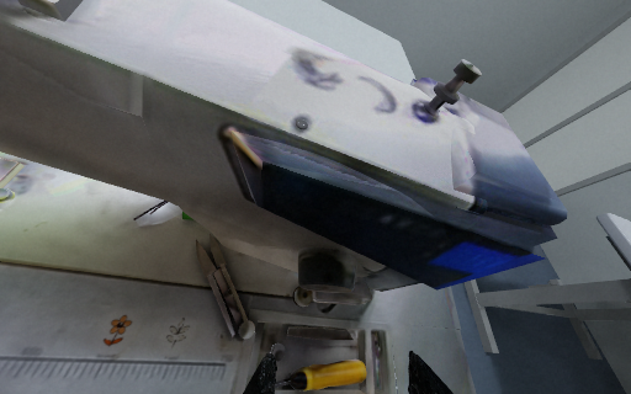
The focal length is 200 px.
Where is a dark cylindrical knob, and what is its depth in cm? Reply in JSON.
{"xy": [335, 273], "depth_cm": 15.9}
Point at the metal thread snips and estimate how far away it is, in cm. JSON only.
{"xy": [227, 291], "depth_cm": 22.9}
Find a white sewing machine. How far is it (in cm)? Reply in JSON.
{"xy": [121, 111], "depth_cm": 7.8}
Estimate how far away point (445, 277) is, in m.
0.170
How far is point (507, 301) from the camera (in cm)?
110.2
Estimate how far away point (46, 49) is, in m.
0.069
